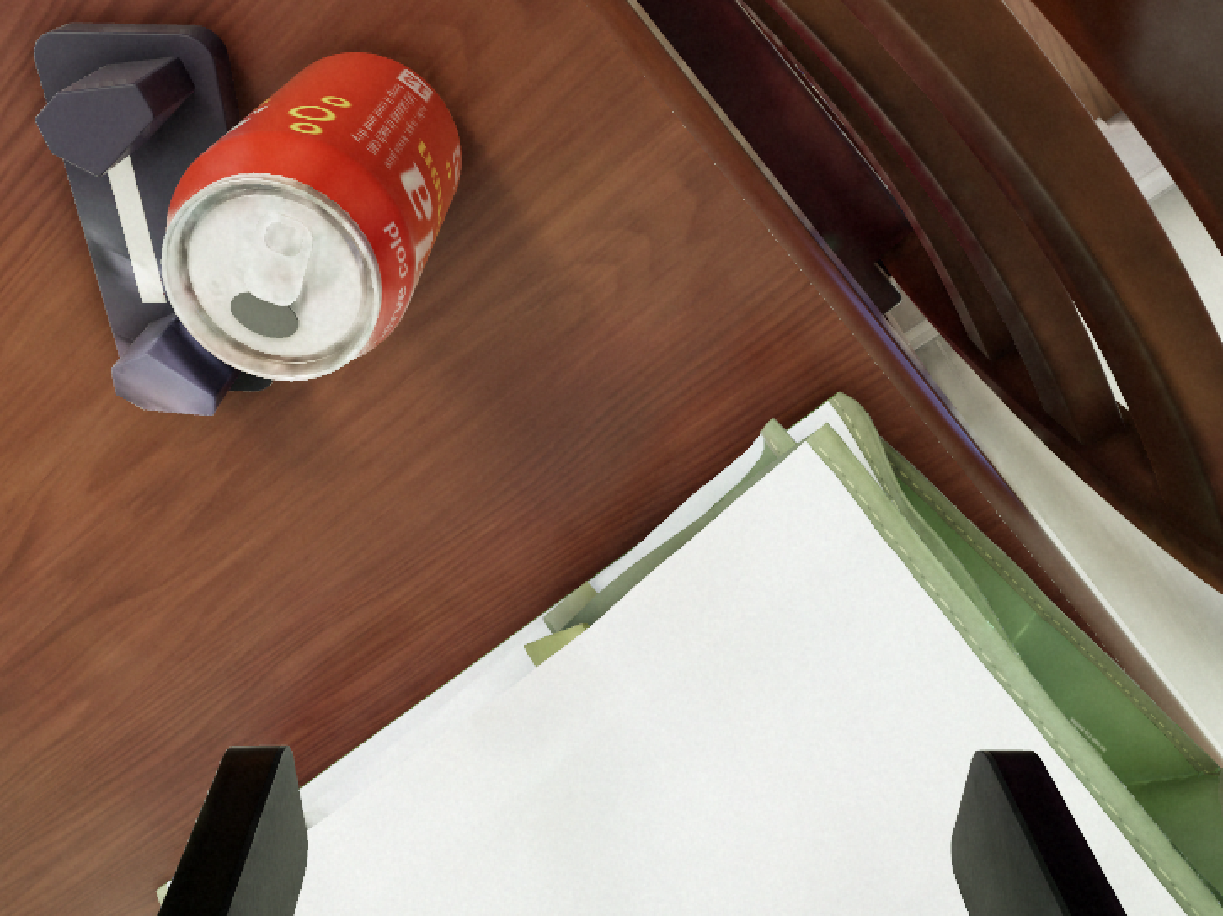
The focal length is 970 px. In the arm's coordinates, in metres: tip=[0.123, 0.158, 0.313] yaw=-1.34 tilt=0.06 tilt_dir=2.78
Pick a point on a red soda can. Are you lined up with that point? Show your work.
Red soda can: at (378, 150)
Spot straight below the gripper: (618, 160)
Error right in the image ≈ -0.065 m
Error up in the image ≈ 0.030 m
Image right, in the arm's axes = (cos(yaw), sin(yaw)) = (cos(-1.34), sin(-1.34)) = (0.229, -0.973)
Image up, in the arm's axes = (-sin(yaw), cos(yaw)) = (0.973, 0.229)
Move = error right * image right + error up * image up = -0.065 * (0.229, -0.973) + 0.030 * (0.973, 0.229) = (0.014, 0.070) m
Target = tip + move = (0.123, 0.158) + (0.014, 0.070) = (0.137, 0.228) m
Length of the move = sqrt(0.014^2 + 0.070^2) = 0.071 m
Lined up (within 0.02 m)? 0.071 >= 0.02, so no
